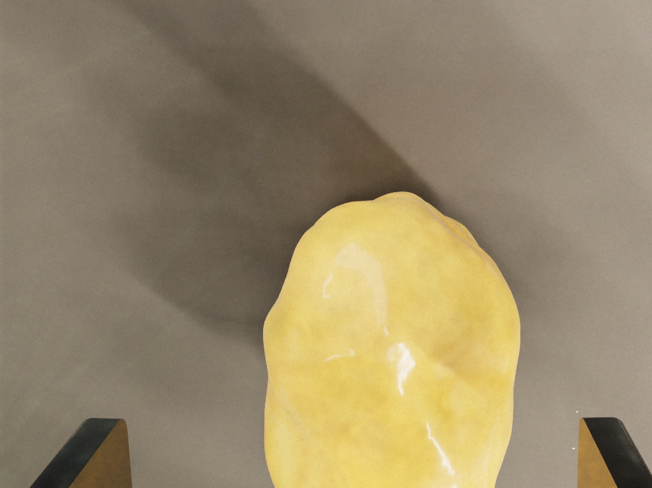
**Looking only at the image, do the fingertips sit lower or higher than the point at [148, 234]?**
lower

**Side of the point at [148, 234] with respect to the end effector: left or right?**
left

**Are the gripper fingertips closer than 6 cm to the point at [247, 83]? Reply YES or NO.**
NO

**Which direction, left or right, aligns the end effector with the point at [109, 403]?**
left

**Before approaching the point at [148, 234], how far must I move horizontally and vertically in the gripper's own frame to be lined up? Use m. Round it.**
left: 0.06 and up: 0.03

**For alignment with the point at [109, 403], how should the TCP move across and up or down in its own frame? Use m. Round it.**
left: 0.09 and down: 0.03

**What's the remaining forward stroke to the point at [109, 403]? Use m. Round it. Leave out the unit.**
0.09

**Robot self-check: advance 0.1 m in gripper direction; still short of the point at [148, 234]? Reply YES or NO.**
NO

